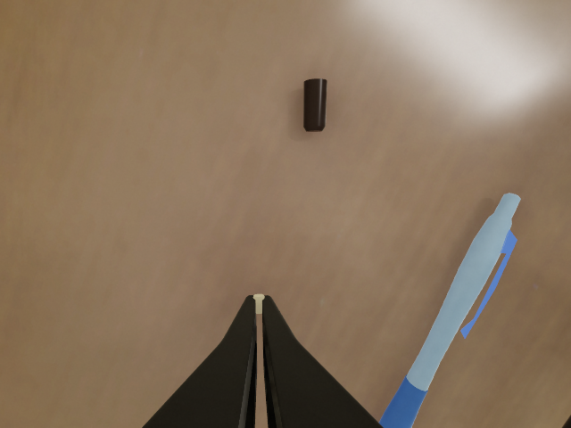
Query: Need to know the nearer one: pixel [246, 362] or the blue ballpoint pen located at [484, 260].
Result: pixel [246, 362]
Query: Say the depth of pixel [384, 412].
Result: 138 millimetres
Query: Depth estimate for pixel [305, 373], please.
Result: 61 millimetres
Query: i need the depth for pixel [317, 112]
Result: 103 millimetres
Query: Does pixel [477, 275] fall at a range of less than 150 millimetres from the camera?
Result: yes
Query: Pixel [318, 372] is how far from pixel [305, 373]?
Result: 3 millimetres
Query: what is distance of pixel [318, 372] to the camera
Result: 62 millimetres
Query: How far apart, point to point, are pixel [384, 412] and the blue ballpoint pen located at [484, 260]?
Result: 81 millimetres
